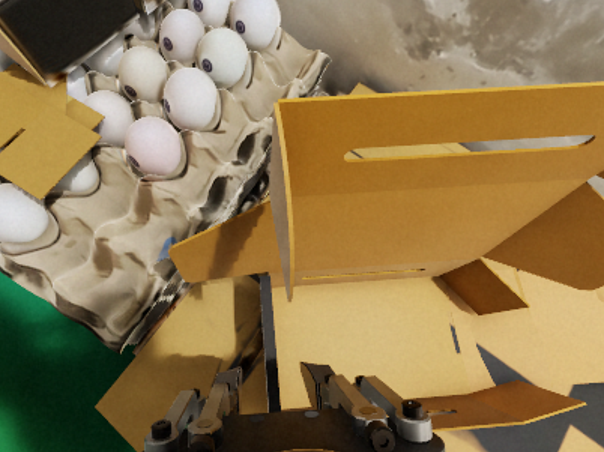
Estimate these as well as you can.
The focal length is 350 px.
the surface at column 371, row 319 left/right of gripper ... right
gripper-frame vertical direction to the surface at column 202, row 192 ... up
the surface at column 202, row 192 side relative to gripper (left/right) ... left
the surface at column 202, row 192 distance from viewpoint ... 30.4 cm
